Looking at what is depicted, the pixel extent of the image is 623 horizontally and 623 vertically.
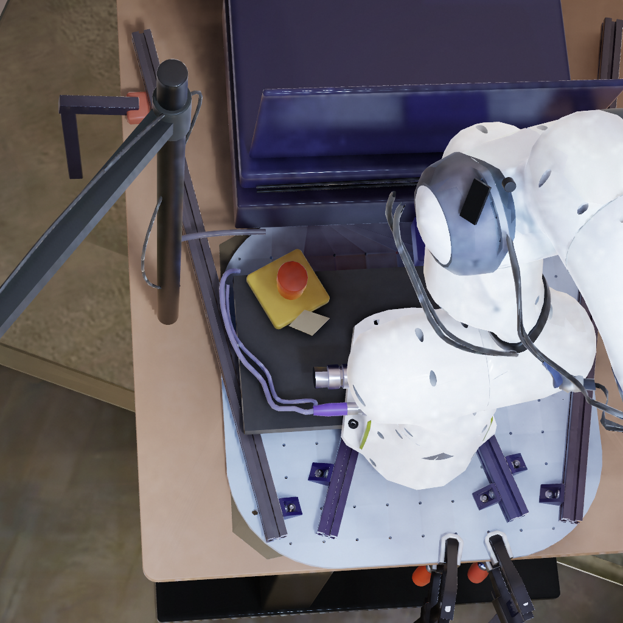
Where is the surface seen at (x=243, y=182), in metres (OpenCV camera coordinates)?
(-0.082, -0.156, 2.039)

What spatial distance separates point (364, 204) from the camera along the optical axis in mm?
2075

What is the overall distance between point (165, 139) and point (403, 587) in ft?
4.75

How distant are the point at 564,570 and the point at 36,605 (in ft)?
2.89

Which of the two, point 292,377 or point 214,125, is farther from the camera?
point 214,125

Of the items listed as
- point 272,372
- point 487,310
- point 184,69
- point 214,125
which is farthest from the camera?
point 214,125

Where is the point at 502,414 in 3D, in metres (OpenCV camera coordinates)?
(0.238, 0.127, 2.089)

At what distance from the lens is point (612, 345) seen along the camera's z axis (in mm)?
1255

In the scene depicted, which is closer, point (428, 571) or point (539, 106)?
point (539, 106)

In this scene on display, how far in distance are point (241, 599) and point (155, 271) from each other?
832mm

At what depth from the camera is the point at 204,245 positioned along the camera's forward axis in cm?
209.3

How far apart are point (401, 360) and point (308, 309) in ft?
1.38

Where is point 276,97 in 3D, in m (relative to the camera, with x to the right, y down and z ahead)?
(-0.037, -0.228, 1.793)

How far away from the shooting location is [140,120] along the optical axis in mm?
2158

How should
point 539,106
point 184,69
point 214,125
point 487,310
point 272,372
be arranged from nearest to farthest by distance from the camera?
point 184,69
point 487,310
point 539,106
point 272,372
point 214,125

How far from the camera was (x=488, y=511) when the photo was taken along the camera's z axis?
205.1 centimetres

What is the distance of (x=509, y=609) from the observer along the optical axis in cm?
206.9

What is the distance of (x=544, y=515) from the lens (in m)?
2.06

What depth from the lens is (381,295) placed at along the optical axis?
2072 millimetres

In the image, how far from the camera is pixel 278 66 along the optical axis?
2066mm

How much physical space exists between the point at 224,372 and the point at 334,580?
832 mm

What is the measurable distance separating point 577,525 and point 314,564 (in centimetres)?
33.0

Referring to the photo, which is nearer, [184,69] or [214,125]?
[184,69]
